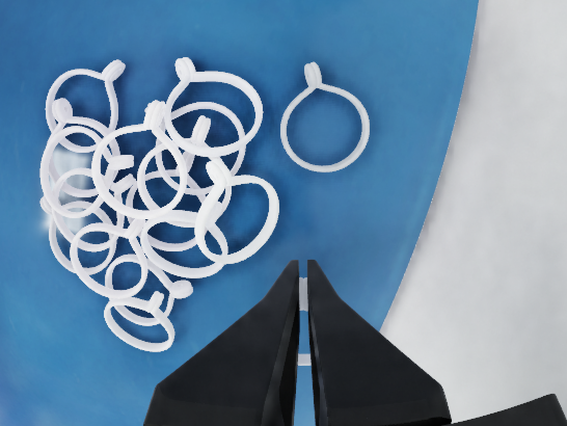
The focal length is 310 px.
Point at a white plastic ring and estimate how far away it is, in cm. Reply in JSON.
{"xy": [308, 72], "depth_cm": 13.6}
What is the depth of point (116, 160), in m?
0.126
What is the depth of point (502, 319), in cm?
10.8
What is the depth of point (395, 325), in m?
0.188
